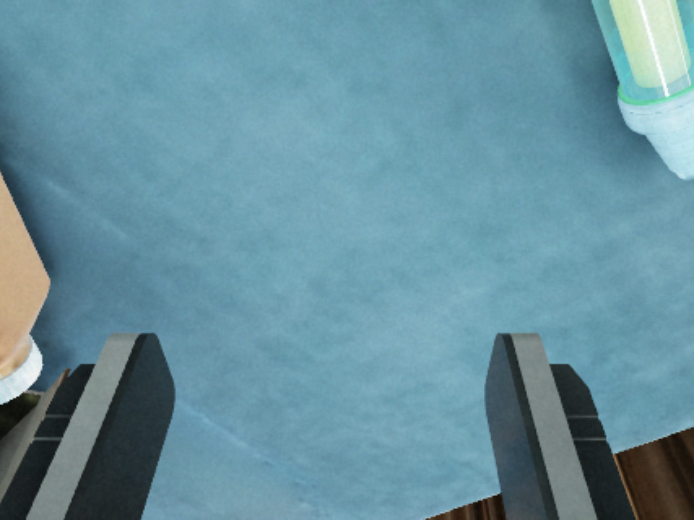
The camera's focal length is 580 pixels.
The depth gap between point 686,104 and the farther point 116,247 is 85 mm.
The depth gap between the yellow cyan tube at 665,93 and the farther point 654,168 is 52 mm.
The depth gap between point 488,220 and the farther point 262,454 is 123 mm.
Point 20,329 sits 253 mm from the camera.
